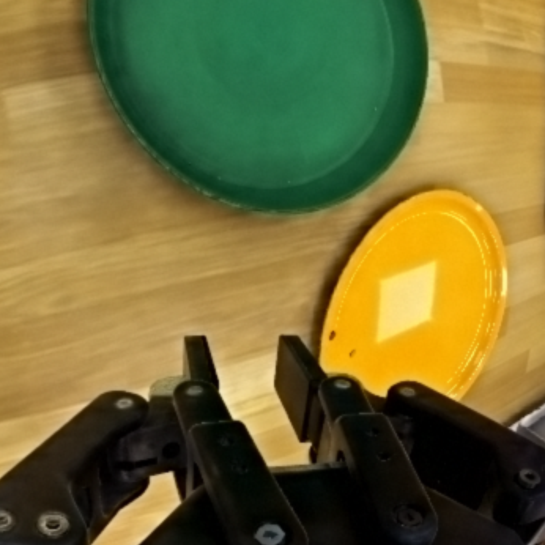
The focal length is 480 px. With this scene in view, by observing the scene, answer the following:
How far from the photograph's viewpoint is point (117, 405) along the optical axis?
0.109 m

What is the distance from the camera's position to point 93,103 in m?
0.199

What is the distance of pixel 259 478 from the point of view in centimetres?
8.3

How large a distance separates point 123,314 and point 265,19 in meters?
0.166

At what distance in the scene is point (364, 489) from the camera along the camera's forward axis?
0.085 m

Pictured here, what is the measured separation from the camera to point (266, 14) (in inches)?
8.81

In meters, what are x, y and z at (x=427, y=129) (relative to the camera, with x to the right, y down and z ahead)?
(0.101, -0.089, 0.292)

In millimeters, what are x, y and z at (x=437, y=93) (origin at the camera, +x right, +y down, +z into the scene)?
(110, -113, 289)

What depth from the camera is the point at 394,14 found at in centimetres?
25.3

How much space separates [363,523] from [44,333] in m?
0.185

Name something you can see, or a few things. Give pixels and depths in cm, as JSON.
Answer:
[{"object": "green plate", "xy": [328, 48], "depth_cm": 24.4}]

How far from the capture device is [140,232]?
225 mm

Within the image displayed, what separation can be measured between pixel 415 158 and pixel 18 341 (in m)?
0.251

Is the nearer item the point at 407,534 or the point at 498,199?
the point at 407,534

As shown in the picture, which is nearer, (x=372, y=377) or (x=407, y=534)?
(x=407, y=534)

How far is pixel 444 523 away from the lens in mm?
82

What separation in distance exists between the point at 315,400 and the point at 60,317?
0.141 meters

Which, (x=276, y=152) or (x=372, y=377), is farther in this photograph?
(x=372, y=377)
